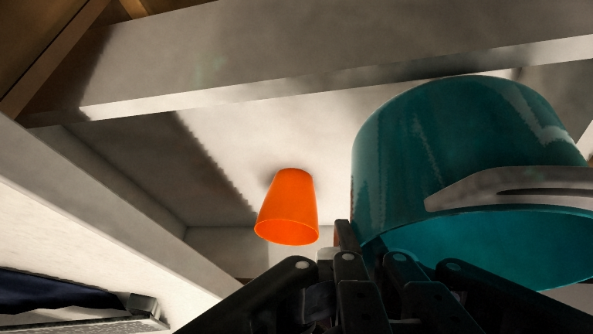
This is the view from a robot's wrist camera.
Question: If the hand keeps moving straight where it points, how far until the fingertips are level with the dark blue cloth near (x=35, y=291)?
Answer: Approx. 152 mm

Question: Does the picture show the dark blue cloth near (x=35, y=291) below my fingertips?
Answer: Yes

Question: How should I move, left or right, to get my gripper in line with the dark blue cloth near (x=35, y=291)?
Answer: Left

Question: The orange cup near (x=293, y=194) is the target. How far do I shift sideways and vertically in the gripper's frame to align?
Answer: Left by 29 mm, then down by 46 mm

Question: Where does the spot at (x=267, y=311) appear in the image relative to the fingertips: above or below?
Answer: Below

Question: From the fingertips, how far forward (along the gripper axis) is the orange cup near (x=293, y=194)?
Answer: Approx. 203 mm

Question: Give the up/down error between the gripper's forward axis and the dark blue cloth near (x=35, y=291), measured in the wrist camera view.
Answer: Down by 138 mm

